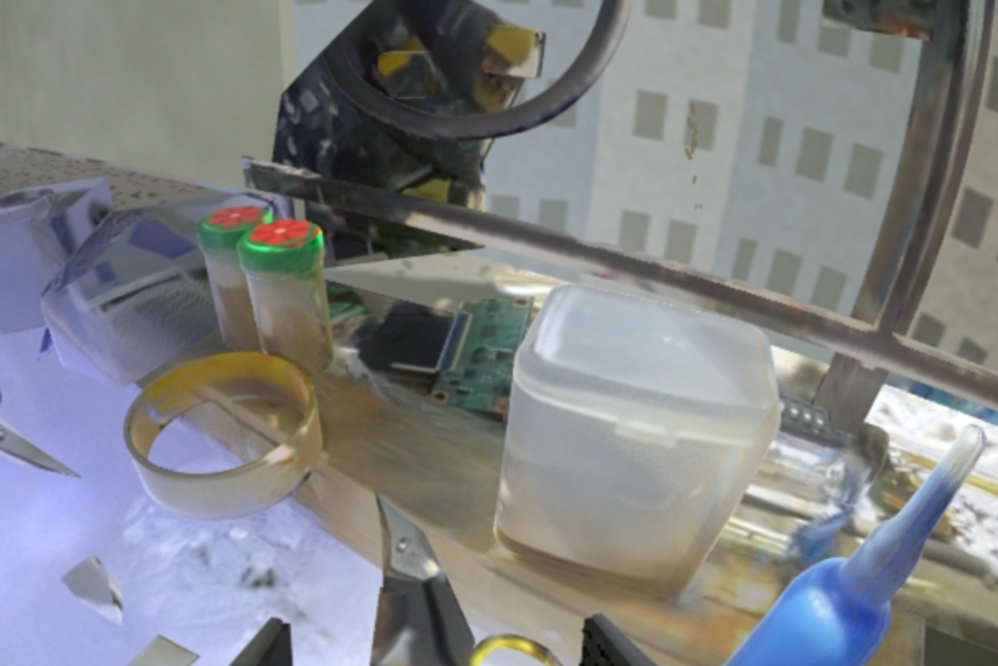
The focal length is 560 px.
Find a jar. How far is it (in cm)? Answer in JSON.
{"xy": [278, 306], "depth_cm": 24.4}
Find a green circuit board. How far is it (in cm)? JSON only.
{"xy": [467, 375], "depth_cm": 25.7}
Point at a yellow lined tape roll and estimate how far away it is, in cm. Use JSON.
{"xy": [250, 375], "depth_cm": 26.3}
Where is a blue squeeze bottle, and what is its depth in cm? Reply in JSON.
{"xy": [837, 610], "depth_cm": 8.6}
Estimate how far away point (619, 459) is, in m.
0.149
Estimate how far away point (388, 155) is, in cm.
29.2
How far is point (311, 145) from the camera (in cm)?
31.5
